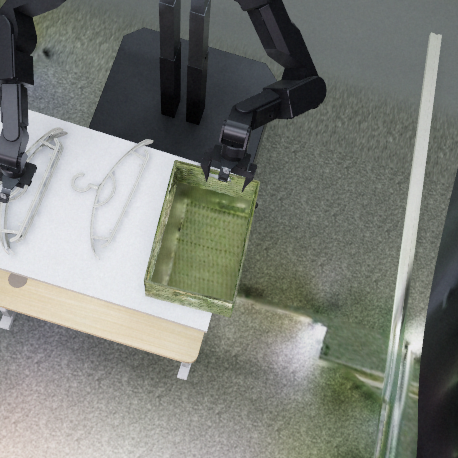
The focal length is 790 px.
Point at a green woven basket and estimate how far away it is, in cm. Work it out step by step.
Location: (210, 220)
Opposite edges: (157, 227), (246, 249)
Apparent span = √((246 - 157)² + (249 - 227)²) = 92 px
True span ≈ 26.2 cm
Distance = focal length · true span / apparent span = 790 · 26.2 / 92 = 225.0 cm
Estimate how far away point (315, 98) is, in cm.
221.4
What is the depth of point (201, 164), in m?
2.107
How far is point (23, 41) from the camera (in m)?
2.065
